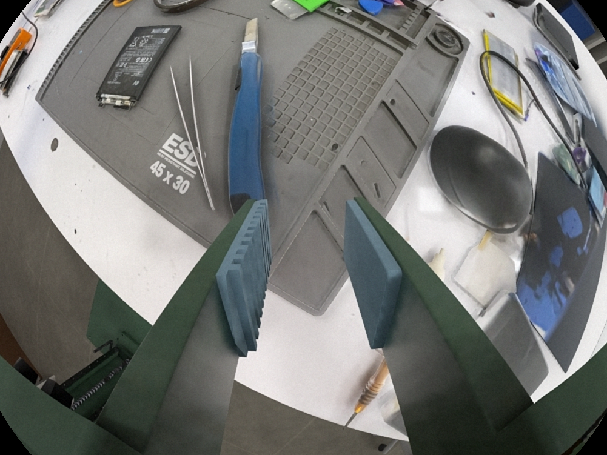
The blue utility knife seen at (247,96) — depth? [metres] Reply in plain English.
The distance between the lens and the blue utility knife seen at (247,96) is 0.146 m.

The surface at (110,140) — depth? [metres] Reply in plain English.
The distance between the lens and the surface at (110,140) is 0.158 m.

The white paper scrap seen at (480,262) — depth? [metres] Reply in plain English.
The distance between the lens and the white paper scrap seen at (480,262) is 0.160 m.

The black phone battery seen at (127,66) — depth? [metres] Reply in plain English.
The distance between the lens and the black phone battery seen at (127,66) is 0.150 m.

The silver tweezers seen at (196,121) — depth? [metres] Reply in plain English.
The distance between the lens and the silver tweezers seen at (196,121) is 0.152 m.

